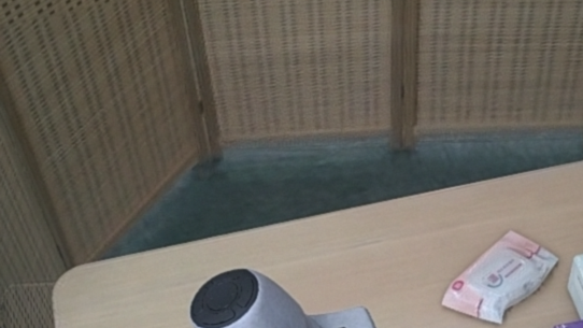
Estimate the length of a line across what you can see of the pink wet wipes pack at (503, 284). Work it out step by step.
Actual size ≈ 9.2 cm
Opposite edges: (477, 258), (519, 301)
Size in the image = sqrt((519 - 477)^2 + (301 - 258)^2) = 60 px
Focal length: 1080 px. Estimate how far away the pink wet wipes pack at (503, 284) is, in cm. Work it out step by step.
Distance from the camera = focal length * actual size / size in the image = 1080 * 9.2 / 60 = 165.6 cm
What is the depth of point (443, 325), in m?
1.57
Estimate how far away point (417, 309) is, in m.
1.59
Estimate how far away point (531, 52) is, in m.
2.52
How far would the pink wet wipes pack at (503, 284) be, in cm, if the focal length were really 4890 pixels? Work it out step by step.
Distance from the camera = focal length * actual size / size in the image = 4890 * 9.2 / 60 = 749.8 cm
